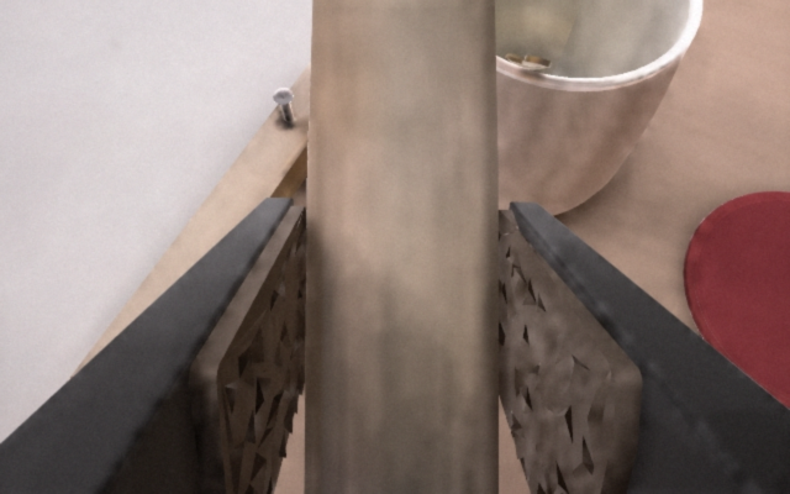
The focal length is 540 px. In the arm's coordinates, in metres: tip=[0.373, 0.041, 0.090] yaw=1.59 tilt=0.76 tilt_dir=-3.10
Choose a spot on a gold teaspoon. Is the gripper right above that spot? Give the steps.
Gold teaspoon: pixel (540, 63)
Going straight down, the gripper lands at: (396, 396)
Error right in the image ≈ 0.035 m
Error up in the image ≈ 0.069 m
Image right, in the arm's axes = (cos(yaw), sin(yaw)) = (cos(1.59), sin(1.59)) = (-0.019, 1.000)
Image up, in the arm's axes = (-sin(yaw), cos(yaw)) = (-1.000, -0.019)
Move = error right * image right + error up * image up = 0.035 * (-0.019, 1.000) + 0.069 * (-1.000, -0.019) = (-0.070, 0.034) m
Goal = tip + move = (0.373, 0.041) + (-0.070, 0.034) = (0.303, 0.075) m
Distance to move = sqrt((-0.070)^2 + 0.034^2) = 0.078 m
Lined up (within 0.02 m)? 0.078 >= 0.02, so no
